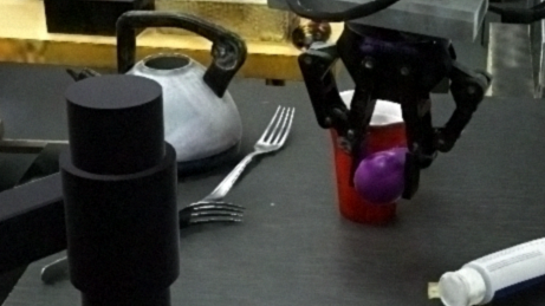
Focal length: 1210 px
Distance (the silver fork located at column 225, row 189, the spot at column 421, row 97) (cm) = 29.8
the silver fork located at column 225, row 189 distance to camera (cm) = 110.1
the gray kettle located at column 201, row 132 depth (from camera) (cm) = 111.3
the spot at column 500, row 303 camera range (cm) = 92.2
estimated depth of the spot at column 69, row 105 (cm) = 38.6
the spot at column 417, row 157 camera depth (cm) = 87.1
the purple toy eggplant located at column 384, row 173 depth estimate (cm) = 87.3
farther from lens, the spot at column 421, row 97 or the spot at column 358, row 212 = spot at column 358, row 212
